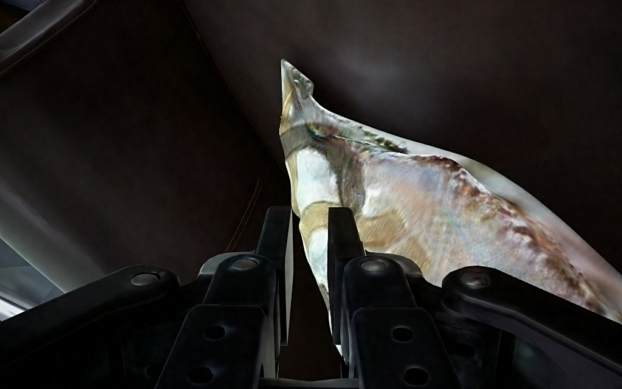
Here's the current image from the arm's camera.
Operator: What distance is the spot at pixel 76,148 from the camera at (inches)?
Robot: approx. 14.7 in
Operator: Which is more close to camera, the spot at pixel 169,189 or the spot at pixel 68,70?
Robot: the spot at pixel 68,70
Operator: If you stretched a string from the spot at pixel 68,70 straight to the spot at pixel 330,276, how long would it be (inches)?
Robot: approx. 13.0 in
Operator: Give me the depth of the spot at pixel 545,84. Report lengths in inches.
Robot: approx. 13.7 in
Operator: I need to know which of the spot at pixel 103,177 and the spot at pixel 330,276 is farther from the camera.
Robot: the spot at pixel 103,177
